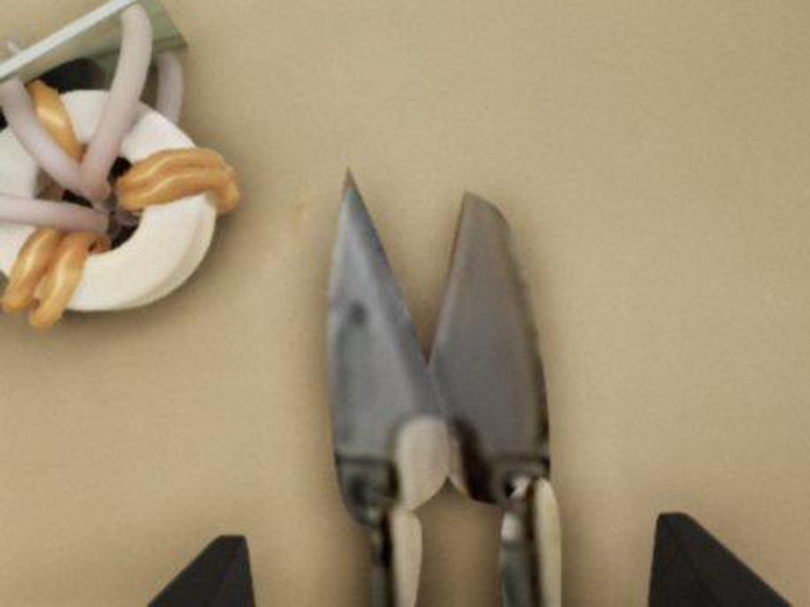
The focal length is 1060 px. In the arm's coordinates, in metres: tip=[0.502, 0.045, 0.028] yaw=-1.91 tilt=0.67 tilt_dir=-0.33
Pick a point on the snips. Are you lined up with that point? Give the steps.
Snips: at (484, 420)
Spot straight below the gripper: (450, 558)
Error right in the image ≈ 0.004 m
Error up in the image ≈ 0.016 m
Image right, in the arm's axes = (cos(yaw), sin(yaw)) = (cos(-1.91), sin(-1.91)) = (-0.333, -0.943)
Image up, in the arm's axes = (-sin(yaw), cos(yaw)) = (0.943, -0.333)
Move = error right × image right + error up × image up = 0.004 × (-0.333, -0.943) + 0.016 × (0.943, -0.333) = (0.014, -0.009) m
Target = tip + move = (0.502, 0.045) + (0.014, -0.009) = (0.516, 0.036) m
Length of the move = √(0.014² + (-0.009)²) = 0.017 m
Lined up (within 0.02 m)? 0.017 < 0.02, so yes
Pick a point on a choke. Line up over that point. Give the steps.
Choke: at (66, 113)
Spot straight below the gripper: (450, 558)
Error right in the image ≈ -0.042 m
Error up in the image ≈ 0.050 m
Image right, in the arm's axes = (cos(yaw), sin(yaw)) = (cos(-1.91), sin(-1.91)) = (-0.333, -0.943)
Image up, in the arm's axes = (-sin(yaw), cos(yaw)) = (0.943, -0.333)
Move = error right × image right + error up × image up = -0.042 × (-0.333, -0.943) + 0.050 × (0.943, -0.333) = (0.061, 0.023) m
Target = tip + move = (0.502, 0.045) + (0.061, 0.023) = (0.563, 0.068) m
Length of the move = √(0.061² + 0.023²) = 0.065 m
Already lined up (within 0.02 m)? 0.065 ≥ 0.02, so no
